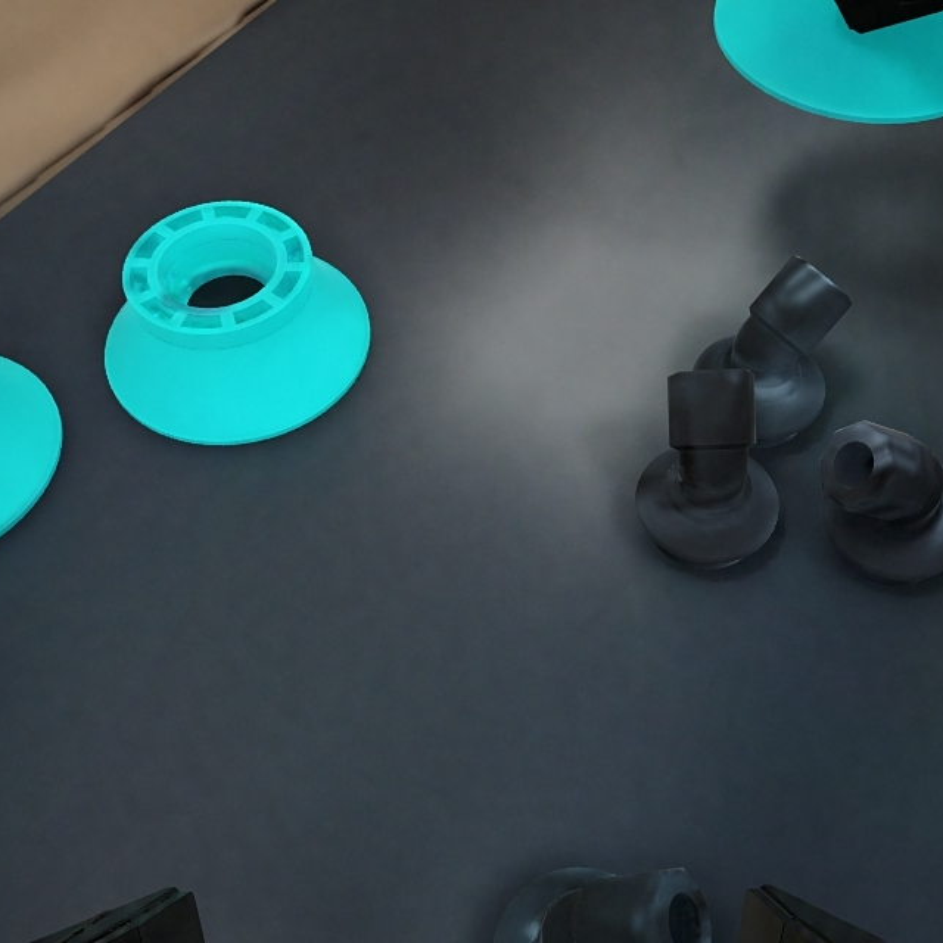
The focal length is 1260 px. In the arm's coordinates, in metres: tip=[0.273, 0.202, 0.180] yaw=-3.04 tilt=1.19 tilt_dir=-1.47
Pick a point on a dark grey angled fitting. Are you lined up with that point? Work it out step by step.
Dark grey angled fitting: pixel (920, 535)
Spot straight below the gripper: below the image
Gap right in the image ≈ 0.085 m
Gap up in the image ≈ 0.095 m
Image right, in the arm's axes = (cos(yaw), sin(yaw)) = (cos(-3.04), sin(-3.04)) = (-0.995, -0.101)
Image up, in the arm's axes = (-sin(yaw), cos(yaw)) = (0.101, -0.995)
Move = gap right × image right + gap up × image up = 0.085 × (-0.995, -0.101) + 0.095 × (0.101, -0.995) = (-0.075, -0.103) m
Target = tip + move = (0.273, 0.202) + (-0.075, -0.103) = (0.198, 0.099) m
Distance to move = √((-0.075)² + (-0.103)²) = 0.127 m
Lined up (within 0.02 m)? 0.127 ≥ 0.02, so no
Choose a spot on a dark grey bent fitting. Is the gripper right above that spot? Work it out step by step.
Dark grey bent fitting: pixel (693, 494)
Spot straight below the gripper: below the image
Gap right in the image ≈ 0.039 m
Gap up in the image ≈ 0.102 m
Image right, in the arm's axes = (cos(yaw), sin(yaw)) = (cos(-3.04), sin(-3.04)) = (-0.995, -0.101)
Image up, in the arm's axes = (-sin(yaw), cos(yaw)) = (0.101, -0.995)
Move = gap right × image right + gap up × image up = 0.039 × (-0.995, -0.101) + 0.102 × (0.101, -0.995) = (-0.029, -0.105) m
Target = tip + move = (0.273, 0.202) + (-0.029, -0.105) = (0.244, 0.097) m
Distance to move = √((-0.029)² + (-0.105)²) = 0.109 m
Lined up (within 0.02 m)? 0.109 ≥ 0.02, so no
